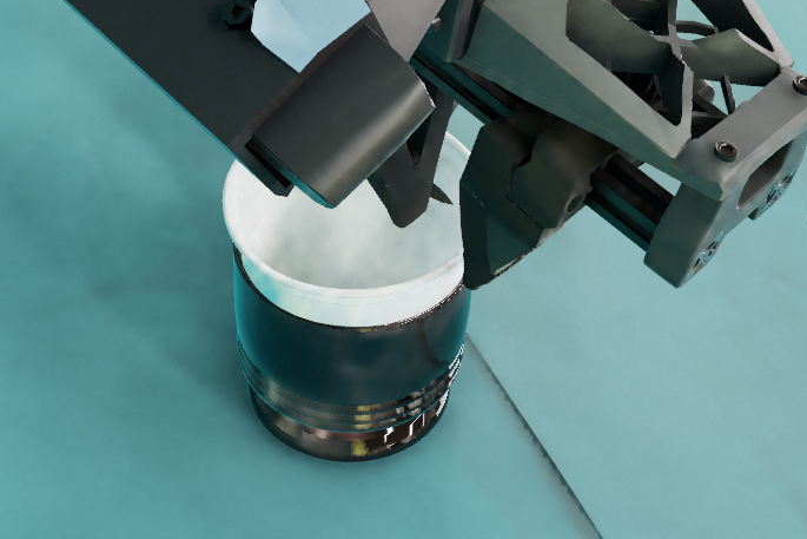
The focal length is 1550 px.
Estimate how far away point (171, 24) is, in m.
0.258
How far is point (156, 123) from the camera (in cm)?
60.0
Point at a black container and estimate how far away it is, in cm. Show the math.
Location: (342, 392)
Endpoints: (236, 343), (455, 377)
Span in pixels = √((455 − 236)² + (377 − 343)²) = 222 px
True span ≈ 6.9 cm
Depth = focal length × true span / span in pixels = 1550 × 6.9 / 222 = 48.2 cm
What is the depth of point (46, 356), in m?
0.511
